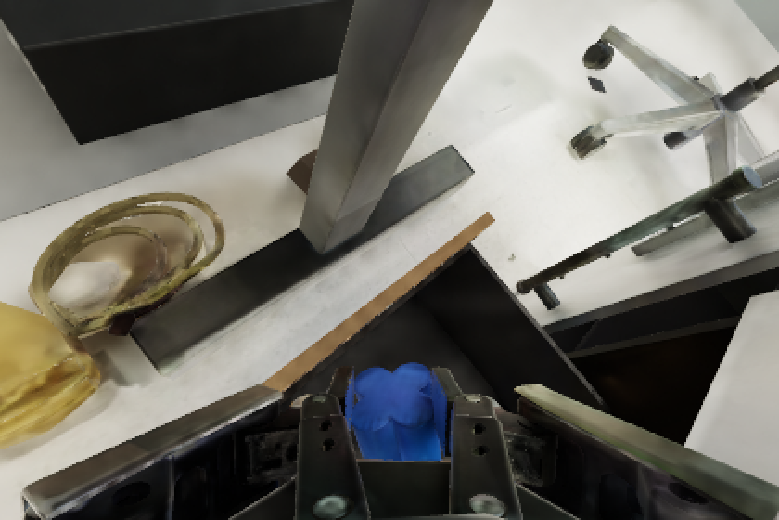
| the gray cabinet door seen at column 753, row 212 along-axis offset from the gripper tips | 10.5 centimetres |
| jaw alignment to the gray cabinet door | right 26.1 centimetres; up 9.2 centimetres |
